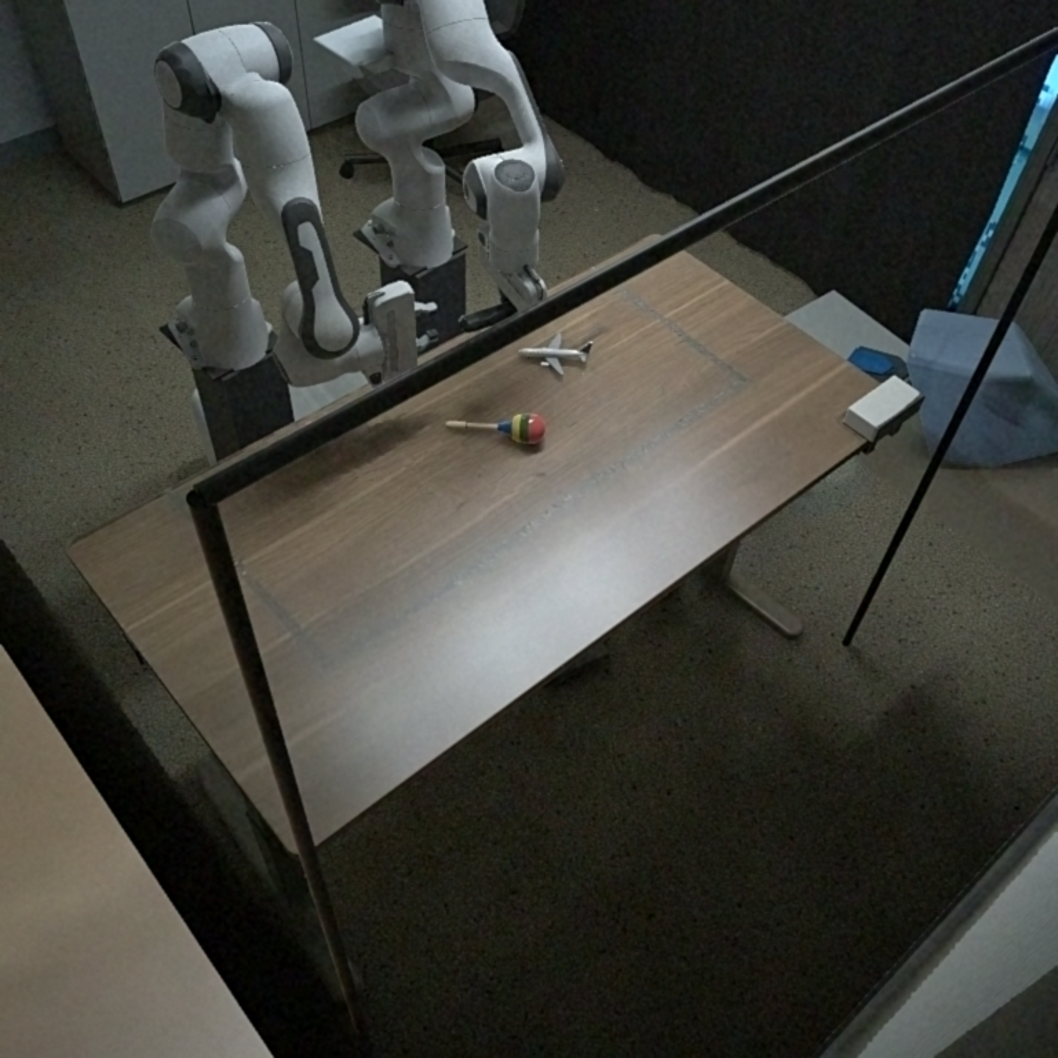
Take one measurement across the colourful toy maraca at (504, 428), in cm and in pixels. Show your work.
Real span ~ 19.4 cm
Opposite edges: (446, 428), (545, 428)
Apparent span = 545 - 446 = 99 px
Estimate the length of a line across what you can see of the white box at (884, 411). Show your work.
Real span ~ 8.5 cm
Opposite edges: (870, 392), (896, 426)
Apparent span = sqrt((896 - 870)**2 + (426 - 392)**2) = 43 px
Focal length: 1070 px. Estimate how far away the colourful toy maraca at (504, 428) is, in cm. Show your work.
Distance from the camera = focal length * real span / apparent span = 1070 * 19.4 / 99 = 209.7 cm
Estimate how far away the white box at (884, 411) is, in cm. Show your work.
Distance from the camera = focal length * real span / apparent span = 1070 * 8.5 / 43 = 211.5 cm
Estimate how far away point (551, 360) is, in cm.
218.8
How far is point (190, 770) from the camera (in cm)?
252.4
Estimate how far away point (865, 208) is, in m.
3.387
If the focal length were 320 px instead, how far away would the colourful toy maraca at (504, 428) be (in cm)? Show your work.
Distance from the camera = focal length * real span / apparent span = 320 * 19.4 / 99 = 62.7 cm
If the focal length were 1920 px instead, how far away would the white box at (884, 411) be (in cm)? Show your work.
Distance from the camera = focal length * real span / apparent span = 1920 * 8.5 / 43 = 379.5 cm
